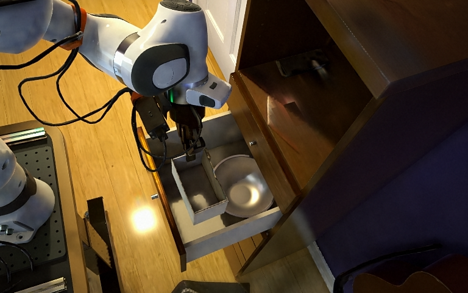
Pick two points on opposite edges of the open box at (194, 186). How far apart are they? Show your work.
True span ≈ 9.1 cm
Edge pixels: (180, 193), (216, 178)
Span in pixels = √((216 − 180)² + (193 − 178)²) = 39 px
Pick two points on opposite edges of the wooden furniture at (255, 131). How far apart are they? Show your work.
True span ≈ 35.3 cm
Edge pixels: (229, 79), (292, 205)
Span in pixels = √((292 − 229)² + (205 − 79)²) = 141 px
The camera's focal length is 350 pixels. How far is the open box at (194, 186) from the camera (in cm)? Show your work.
Distance from the camera = focal length × true span ÷ span in pixels = 350 × 9.1 ÷ 39 = 81.7 cm
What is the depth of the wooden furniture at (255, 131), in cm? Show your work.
Distance from the camera = focal length × true span ÷ span in pixels = 350 × 35.3 ÷ 141 = 87.6 cm
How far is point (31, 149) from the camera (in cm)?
95.8
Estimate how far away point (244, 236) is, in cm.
99.2
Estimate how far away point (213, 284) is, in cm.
166.1
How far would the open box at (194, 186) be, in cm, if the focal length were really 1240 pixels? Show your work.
Distance from the camera = focal length × true span ÷ span in pixels = 1240 × 9.1 ÷ 39 = 289.3 cm
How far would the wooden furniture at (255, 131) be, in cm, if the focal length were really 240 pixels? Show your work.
Distance from the camera = focal length × true span ÷ span in pixels = 240 × 35.3 ÷ 141 = 60.1 cm
